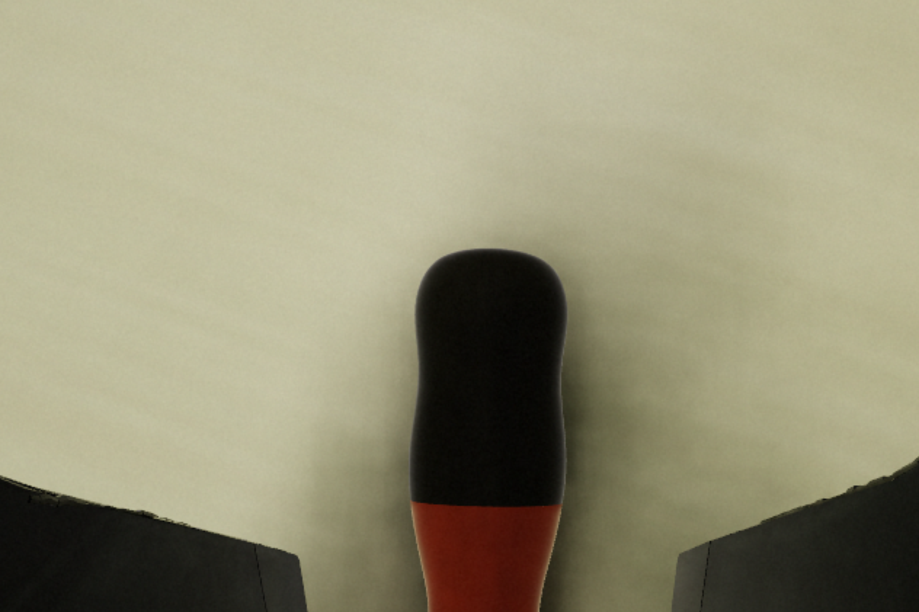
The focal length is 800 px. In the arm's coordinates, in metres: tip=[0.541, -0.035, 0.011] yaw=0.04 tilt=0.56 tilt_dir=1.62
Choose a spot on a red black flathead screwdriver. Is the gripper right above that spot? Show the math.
Red black flathead screwdriver: pixel (512, 436)
Where the gripper would land: (494, 528)
Error right in the image ~ 0.003 m
Error up in the image ~ 0.016 m
Image right, in the arm's axes = (cos(yaw), sin(yaw)) = (cos(0.04), sin(0.04)) = (0.999, 0.040)
Image up, in the arm's axes = (-sin(yaw), cos(yaw)) = (-0.040, 0.999)
Move = error right * image right + error up * image up = 0.003 * (0.999, 0.040) + 0.016 * (-0.040, 0.999) = (0.002, 0.016) m
Goal = tip + move = (0.541, -0.035) + (0.002, 0.016) = (0.543, -0.019) m
Length of the move = sqrt(0.002**2 + 0.016**2) = 0.016 m
Lined up (within 0.02 m)? 0.016 < 0.02, so yes
